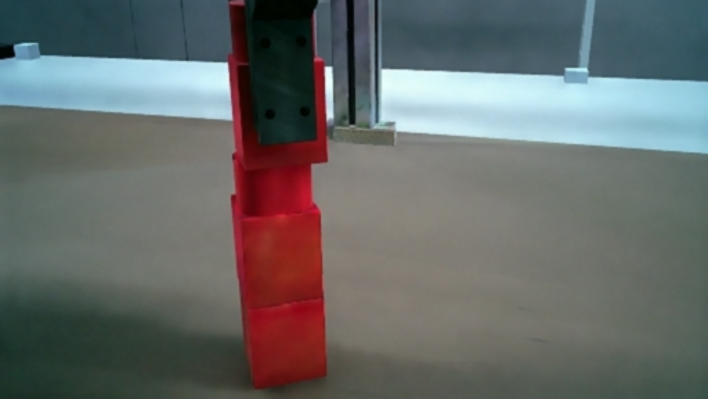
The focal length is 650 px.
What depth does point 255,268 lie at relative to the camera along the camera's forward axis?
10.05 inches

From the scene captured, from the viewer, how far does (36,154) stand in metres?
0.61

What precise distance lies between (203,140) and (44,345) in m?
0.37

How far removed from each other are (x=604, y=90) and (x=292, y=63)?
107.1 centimetres

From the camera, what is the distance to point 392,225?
0.44 metres

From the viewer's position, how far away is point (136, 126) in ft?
2.33

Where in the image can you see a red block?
(267, 262)

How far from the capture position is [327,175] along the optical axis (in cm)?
54.4

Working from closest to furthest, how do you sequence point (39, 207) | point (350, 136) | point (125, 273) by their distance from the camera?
point (125, 273) < point (39, 207) < point (350, 136)

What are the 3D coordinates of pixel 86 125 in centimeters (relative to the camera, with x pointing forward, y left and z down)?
(72.0, 29.8, -8.2)

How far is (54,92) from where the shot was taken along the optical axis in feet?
4.01

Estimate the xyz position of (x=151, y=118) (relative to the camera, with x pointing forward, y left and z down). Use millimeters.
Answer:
(747, 234, -93)

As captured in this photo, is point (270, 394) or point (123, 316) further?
point (123, 316)

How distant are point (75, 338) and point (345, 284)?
0.460 ft

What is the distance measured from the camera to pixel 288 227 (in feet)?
0.83

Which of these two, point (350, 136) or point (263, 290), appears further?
point (350, 136)

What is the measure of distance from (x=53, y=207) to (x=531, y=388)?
0.37 metres

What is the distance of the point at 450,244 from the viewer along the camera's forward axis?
41.0 centimetres
